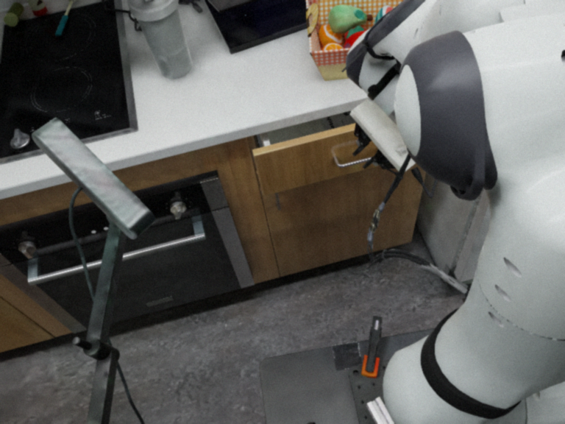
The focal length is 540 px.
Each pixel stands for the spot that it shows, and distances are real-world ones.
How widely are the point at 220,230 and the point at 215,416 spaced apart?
64.5 cm

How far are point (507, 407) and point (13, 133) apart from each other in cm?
110.9

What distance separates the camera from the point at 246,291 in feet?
6.206

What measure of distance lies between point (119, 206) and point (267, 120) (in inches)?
22.06

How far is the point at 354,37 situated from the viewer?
44.09 inches

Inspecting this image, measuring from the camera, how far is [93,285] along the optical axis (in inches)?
58.80

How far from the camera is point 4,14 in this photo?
1.425 metres

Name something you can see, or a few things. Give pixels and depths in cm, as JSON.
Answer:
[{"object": "green pear plush toy", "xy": [348, 14], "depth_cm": 115.1}, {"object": "green cylinder", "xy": [17, 8], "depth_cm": 138.3}, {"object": "shaker bottle", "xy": [172, 65], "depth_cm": 119.1}, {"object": "hob knob", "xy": [23, 139], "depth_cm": 115.8}]

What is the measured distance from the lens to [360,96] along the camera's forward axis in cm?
114.6

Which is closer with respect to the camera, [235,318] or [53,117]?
[53,117]

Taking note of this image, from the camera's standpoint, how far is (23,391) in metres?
1.781

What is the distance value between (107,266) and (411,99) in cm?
46.4

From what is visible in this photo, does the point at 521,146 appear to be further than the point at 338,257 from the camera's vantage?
No

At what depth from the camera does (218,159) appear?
1225 millimetres

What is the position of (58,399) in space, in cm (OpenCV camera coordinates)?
(-72.9, 60.9, 175.5)

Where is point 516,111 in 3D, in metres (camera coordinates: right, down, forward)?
(0.153, -0.066, 0.352)

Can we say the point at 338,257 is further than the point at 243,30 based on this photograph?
Yes

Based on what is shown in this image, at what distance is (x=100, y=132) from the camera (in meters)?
1.157
